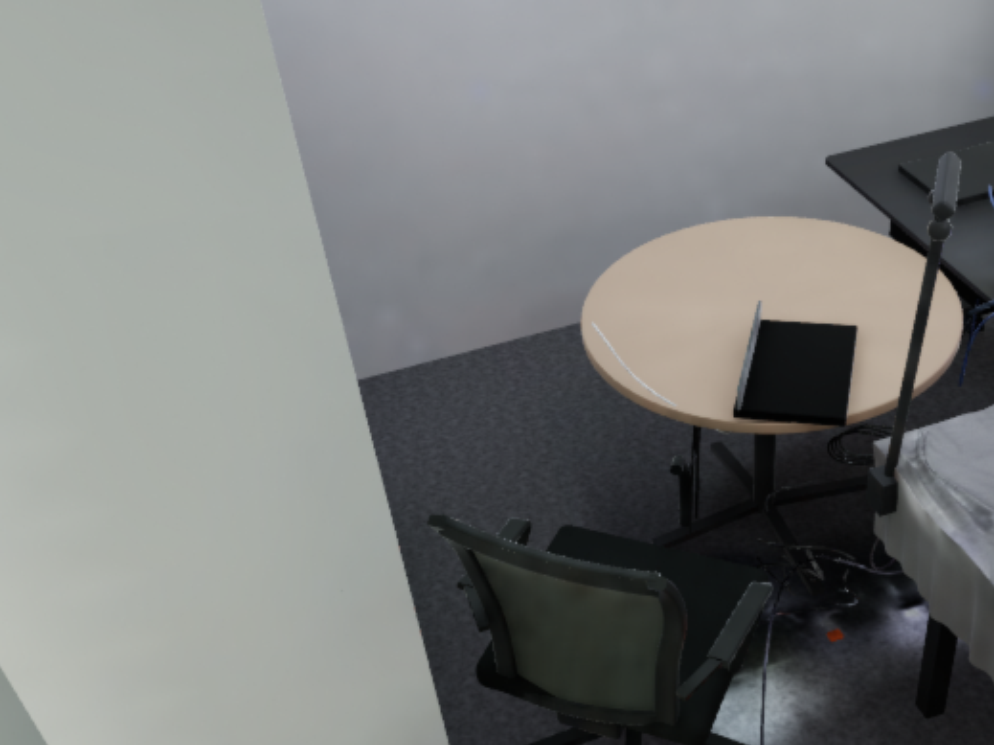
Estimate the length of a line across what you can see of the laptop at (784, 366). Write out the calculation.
Physical span ≈ 23.9 cm
Opposite edges: (745, 358), (852, 380)
Span in pixels = sqrt((852 - 745)^2 + (380 - 358)^2) = 109 px
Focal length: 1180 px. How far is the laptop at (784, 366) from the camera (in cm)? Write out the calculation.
Depth = focal length * physical span / span in pixels = 1180 * 23.9 / 109 = 258.7 cm
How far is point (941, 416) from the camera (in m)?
3.61
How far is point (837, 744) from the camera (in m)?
2.74
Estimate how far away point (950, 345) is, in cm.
270.7
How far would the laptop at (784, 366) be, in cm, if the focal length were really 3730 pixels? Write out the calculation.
Depth = focal length * physical span / span in pixels = 3730 * 23.9 / 109 = 817.9 cm
